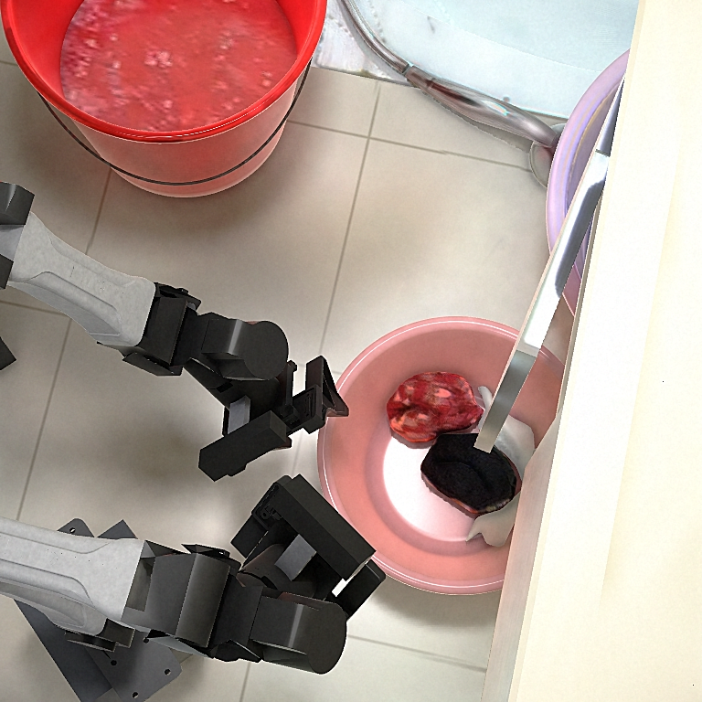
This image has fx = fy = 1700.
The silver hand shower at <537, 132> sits 2.1 m from the camera.
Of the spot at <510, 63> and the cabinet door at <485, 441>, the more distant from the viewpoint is the spot at <510, 63>.
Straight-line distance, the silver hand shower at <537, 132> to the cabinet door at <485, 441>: 0.5 m.
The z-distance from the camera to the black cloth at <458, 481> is 2.0 m.
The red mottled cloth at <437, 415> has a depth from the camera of 2.0 m.
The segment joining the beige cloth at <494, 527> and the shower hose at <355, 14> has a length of 0.7 m.
